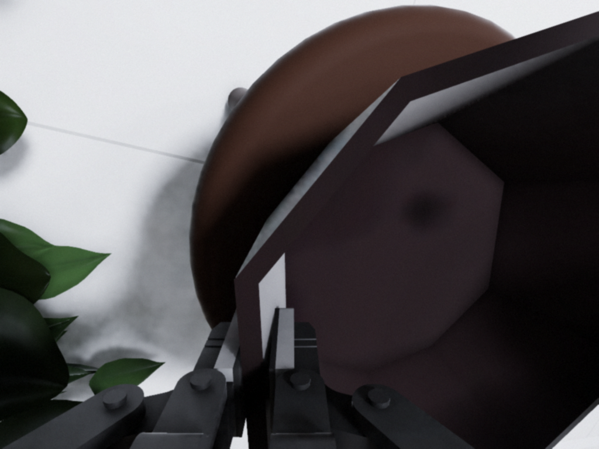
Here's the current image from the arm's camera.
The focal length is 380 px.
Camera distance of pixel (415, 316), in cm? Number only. 21.4
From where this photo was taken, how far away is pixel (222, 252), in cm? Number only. 16.4
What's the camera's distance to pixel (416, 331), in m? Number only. 0.219
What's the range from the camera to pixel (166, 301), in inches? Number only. 14.4
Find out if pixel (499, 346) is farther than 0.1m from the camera yes
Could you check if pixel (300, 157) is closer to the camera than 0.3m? yes
